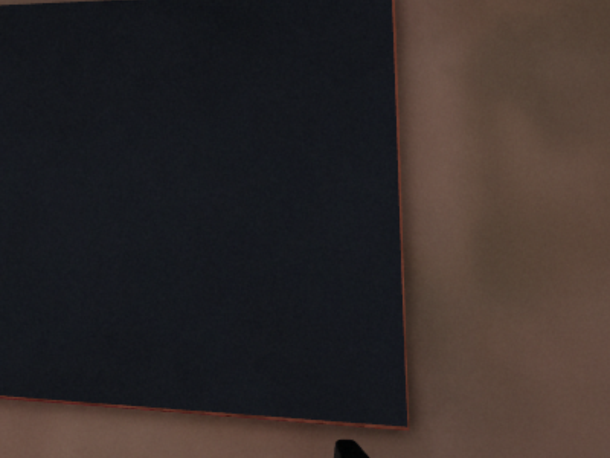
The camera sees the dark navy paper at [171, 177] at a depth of 32 centimetres.
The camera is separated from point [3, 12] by 33 centimetres.
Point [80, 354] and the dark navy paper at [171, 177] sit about 10 centimetres from each other.
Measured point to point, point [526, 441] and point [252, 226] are 16 centimetres apart.
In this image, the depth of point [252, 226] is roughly 31 centimetres.
